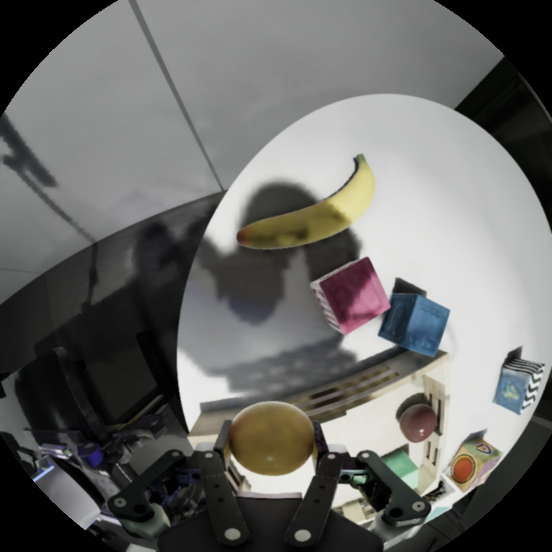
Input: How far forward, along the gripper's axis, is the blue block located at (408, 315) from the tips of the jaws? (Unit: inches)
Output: approximately 1.7 in
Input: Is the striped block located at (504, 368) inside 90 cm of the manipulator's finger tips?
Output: yes
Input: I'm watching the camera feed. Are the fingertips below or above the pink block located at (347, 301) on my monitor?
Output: below
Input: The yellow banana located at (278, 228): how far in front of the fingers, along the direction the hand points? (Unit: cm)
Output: approximately 5.5 cm
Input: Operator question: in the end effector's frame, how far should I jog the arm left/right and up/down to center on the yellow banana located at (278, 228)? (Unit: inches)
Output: 0.2 in to the right, 6.5 in up
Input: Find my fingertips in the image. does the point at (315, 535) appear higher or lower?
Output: lower
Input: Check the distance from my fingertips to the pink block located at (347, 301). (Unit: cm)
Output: approximately 12.2 cm
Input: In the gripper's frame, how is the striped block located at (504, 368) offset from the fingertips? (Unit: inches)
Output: 16.8 in to the right, 2.0 in down, 3.4 in forward
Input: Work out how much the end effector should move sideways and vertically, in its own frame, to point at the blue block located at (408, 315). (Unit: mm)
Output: 133 mm to the right, 79 mm up
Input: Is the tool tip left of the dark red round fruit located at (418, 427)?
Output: yes
